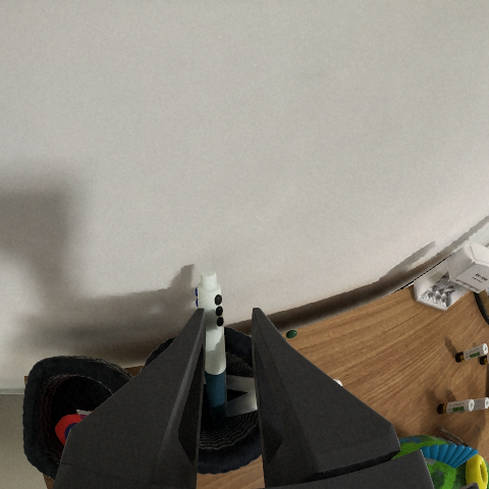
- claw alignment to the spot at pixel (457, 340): Right 32 cm / down 15 cm
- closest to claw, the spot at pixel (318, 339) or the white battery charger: The spot at pixel (318, 339)
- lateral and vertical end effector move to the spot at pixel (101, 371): Left 8 cm / down 6 cm
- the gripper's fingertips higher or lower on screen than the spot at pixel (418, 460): Higher
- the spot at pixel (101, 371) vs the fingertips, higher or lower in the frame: Lower
